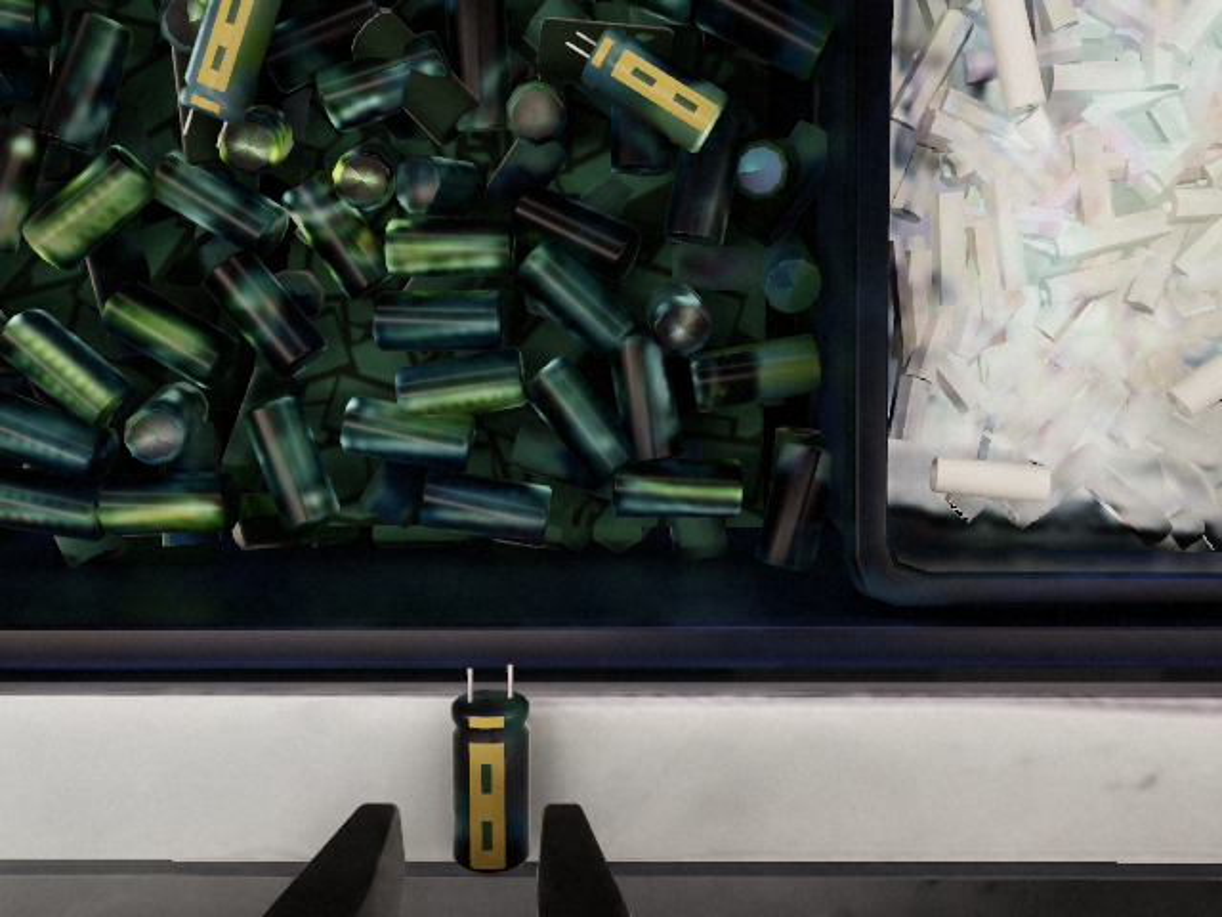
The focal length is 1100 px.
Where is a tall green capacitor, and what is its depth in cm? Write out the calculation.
Location: (485, 841)
Opposite edges: (490, 690), (490, 873)
Apparent size = 873 - 690 = 183 px
True size ≈ 2.1 cm
Depth = focal length · true size / apparent size = 1100 · 2.1 / 183 = 12.6 cm
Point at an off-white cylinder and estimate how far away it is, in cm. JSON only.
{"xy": [1186, 390], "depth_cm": 14.4}
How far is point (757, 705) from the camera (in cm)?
14.0
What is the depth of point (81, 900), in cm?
20.6
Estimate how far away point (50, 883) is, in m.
0.205
